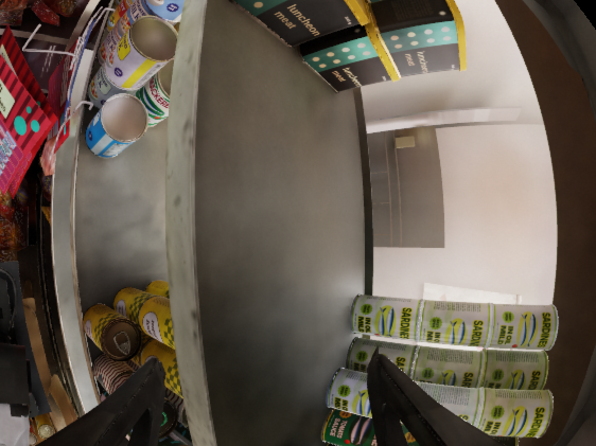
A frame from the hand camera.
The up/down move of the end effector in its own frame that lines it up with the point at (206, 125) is 8.0 cm up.
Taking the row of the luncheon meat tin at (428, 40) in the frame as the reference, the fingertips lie below it.
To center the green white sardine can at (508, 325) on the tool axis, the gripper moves 25.8 cm to the right and 8.2 cm down.
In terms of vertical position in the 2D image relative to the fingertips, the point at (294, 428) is further down.
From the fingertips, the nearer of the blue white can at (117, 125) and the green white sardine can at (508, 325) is the green white sardine can.
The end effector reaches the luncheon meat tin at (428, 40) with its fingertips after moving 14.8 cm to the right, 17.4 cm up and 17.5 cm forward.
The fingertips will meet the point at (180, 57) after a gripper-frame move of 5.1 cm to the left, 12.5 cm up and 10.6 cm forward.
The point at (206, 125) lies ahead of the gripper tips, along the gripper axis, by 9.9 cm.
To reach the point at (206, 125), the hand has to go left.
